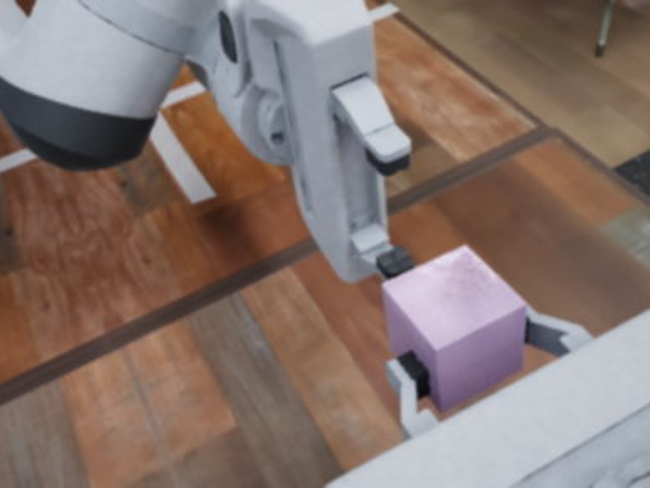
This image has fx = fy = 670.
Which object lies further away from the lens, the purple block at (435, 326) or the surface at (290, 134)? the surface at (290, 134)
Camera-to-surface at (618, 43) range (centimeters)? about 192.5cm
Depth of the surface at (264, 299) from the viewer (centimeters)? about 58.1cm
